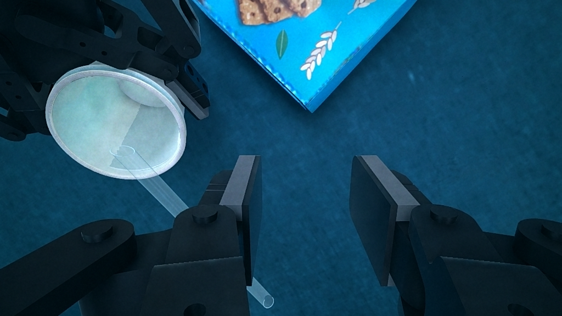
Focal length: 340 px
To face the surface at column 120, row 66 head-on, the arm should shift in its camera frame up.
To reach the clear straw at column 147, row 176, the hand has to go left.
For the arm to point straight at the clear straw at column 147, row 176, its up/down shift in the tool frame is 0.030 m down.
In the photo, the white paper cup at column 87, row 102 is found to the left of the gripper.
